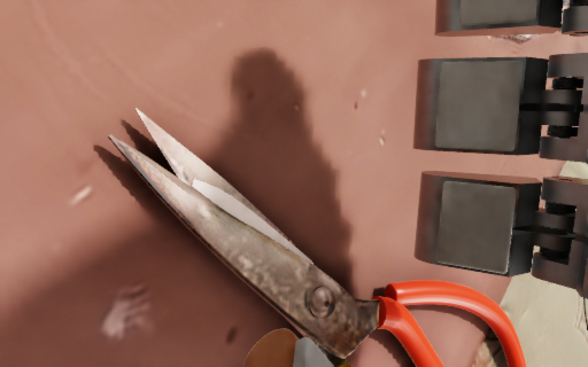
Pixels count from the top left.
The scissors near [275, 258] lies at roughly 6.5 inches from the camera.
The spot at pixel [292, 192] sits 7.2 inches from the camera.
In this image, the depth of the spot at pixel [115, 323] is roughly 5.6 inches.
